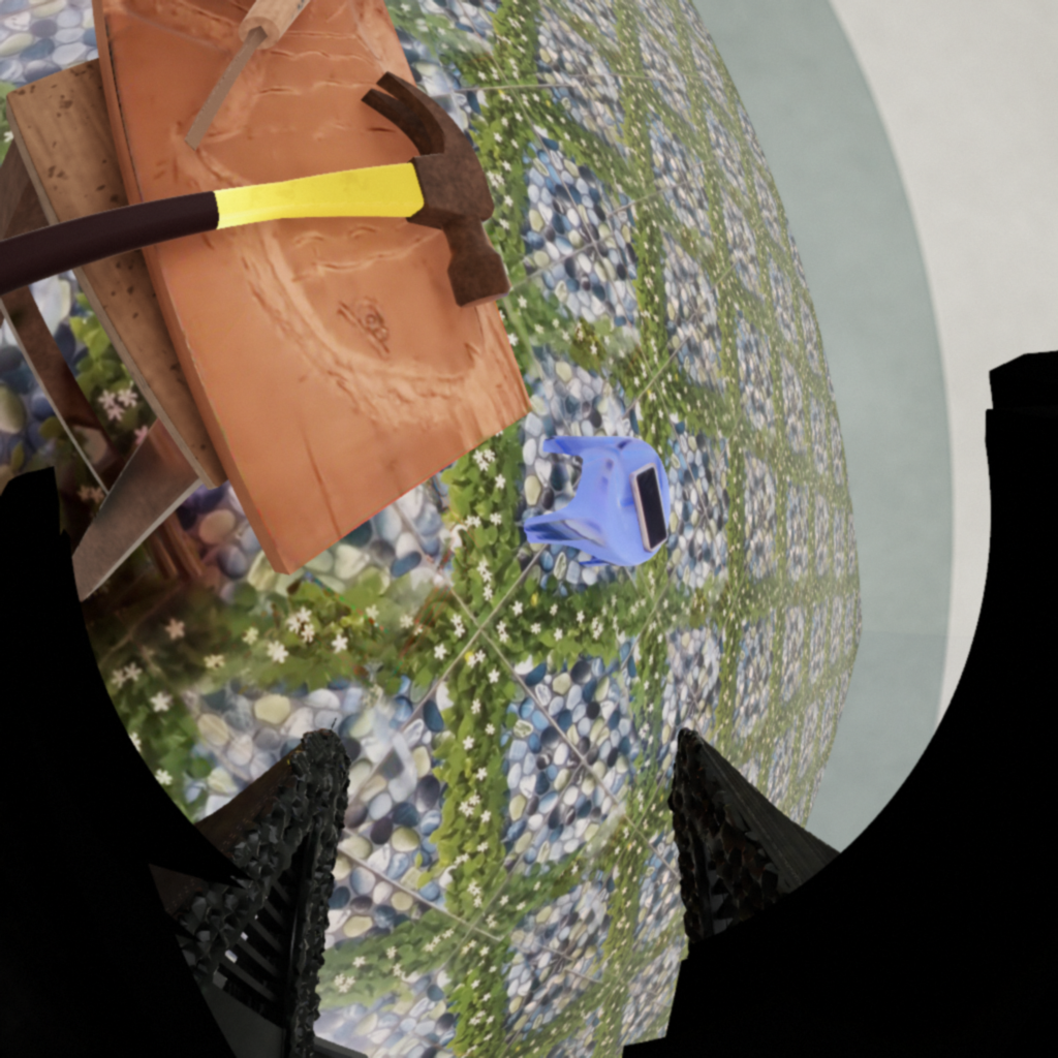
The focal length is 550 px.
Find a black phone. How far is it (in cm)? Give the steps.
Pixel: (645, 499)
Endpoints: (641, 467), (657, 548)
Span in the image = √((657 − 641)² + (548 − 467)²) = 83 px
Actual span ≈ 14.3 cm
Distance = focal length × actual span / span in the image = 550 × 14.3 / 83 = 94.8 cm
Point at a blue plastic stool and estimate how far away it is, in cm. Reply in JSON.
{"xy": [597, 526], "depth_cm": 83.7}
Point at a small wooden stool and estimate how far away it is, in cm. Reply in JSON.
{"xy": [119, 288], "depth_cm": 16.5}
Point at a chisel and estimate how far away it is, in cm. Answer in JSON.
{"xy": [280, 13], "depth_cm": 15.6}
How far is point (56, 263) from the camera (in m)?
0.125
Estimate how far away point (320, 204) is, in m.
0.193
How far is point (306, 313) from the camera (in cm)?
21.3
